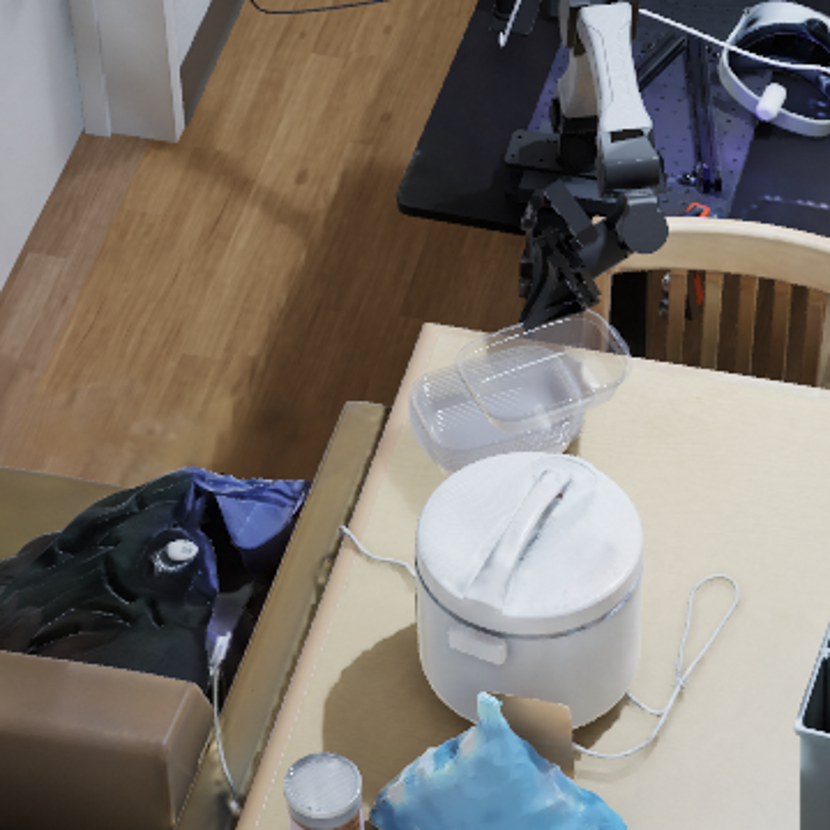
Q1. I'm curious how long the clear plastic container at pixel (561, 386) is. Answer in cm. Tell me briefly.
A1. around 21cm

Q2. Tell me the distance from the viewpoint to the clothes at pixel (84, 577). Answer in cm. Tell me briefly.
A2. 470cm from the camera.

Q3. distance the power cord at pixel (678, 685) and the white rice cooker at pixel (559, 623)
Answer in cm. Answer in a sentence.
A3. The distance is about 26cm.

